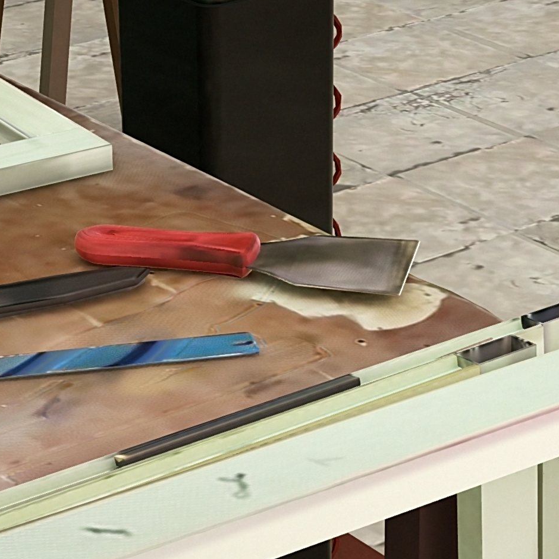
Query: Please estimate how far the blue hacksaw blade near column 60, row 358 lies from the brown wooden stool near column 57, row 47.
Result: ~2.21 m
Query: Point column 280, row 25 vs the scissors near column 13, row 296: is the first one nearer the camera? Yes or no?
Result: No
Query: Give me the range from the camera to point column 291, row 380.
Result: ~1.24 m
Query: From the camera, how far is the red handled scraper near column 304, row 256?
Result: ~1.37 m
Query: how far away is point column 431, row 336 from the camera in this shot
Result: ~1.29 m
Query: what is distance of the brown wooden stool near column 57, row 47 to the camera
Result: ~3.42 m
Query: Along the viewing direction, how far away is the blue hacksaw blade near column 60, row 358?
Result: ~1.26 m
